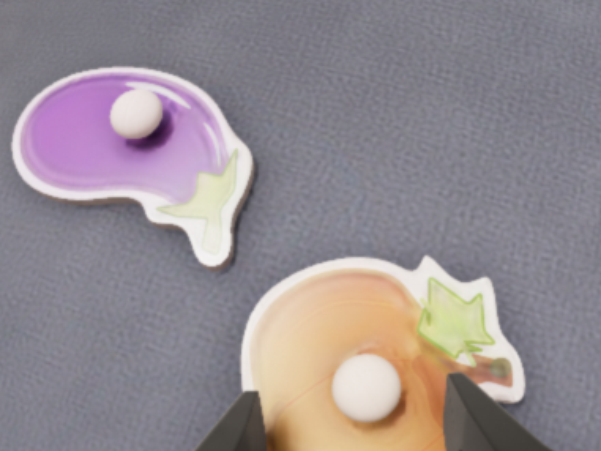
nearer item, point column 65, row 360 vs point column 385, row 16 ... point column 65, row 360
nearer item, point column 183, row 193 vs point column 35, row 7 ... point column 183, row 193
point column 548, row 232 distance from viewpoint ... 14 cm
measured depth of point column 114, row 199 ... 15 cm
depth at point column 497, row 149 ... 15 cm
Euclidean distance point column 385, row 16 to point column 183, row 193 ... 8 cm
